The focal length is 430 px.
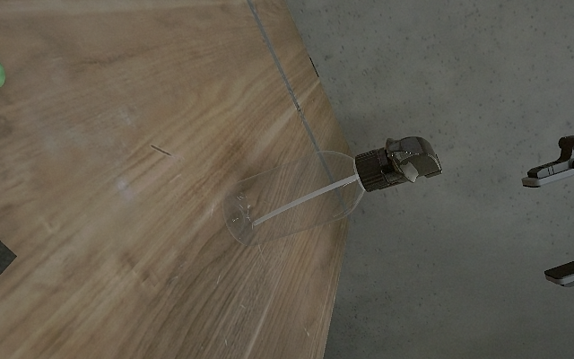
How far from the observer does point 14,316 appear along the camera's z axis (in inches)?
7.60

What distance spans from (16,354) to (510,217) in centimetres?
94.4

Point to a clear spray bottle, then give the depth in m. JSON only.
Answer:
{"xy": [260, 216], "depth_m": 0.357}

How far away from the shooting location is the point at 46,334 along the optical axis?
20.3 cm

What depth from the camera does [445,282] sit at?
3.328 feet

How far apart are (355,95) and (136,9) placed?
59.5cm

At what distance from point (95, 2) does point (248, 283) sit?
25.4cm

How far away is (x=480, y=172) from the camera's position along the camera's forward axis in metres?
0.898

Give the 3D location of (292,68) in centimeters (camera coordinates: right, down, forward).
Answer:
(1.0, -18.8, 73.3)

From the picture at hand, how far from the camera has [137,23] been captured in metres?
0.357

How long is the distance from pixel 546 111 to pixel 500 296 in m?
0.435

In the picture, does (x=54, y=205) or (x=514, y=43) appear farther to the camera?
(x=514, y=43)

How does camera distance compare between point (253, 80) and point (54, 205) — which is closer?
point (54, 205)

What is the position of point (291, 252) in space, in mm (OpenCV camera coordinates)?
(6, 82, 484)

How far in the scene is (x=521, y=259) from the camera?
95.2 cm

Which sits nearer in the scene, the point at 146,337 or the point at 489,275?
the point at 146,337

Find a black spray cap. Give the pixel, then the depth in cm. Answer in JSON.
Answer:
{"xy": [409, 154], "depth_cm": 31.1}

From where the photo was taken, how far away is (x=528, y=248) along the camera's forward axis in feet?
3.079

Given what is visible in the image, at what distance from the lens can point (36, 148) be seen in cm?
23.1
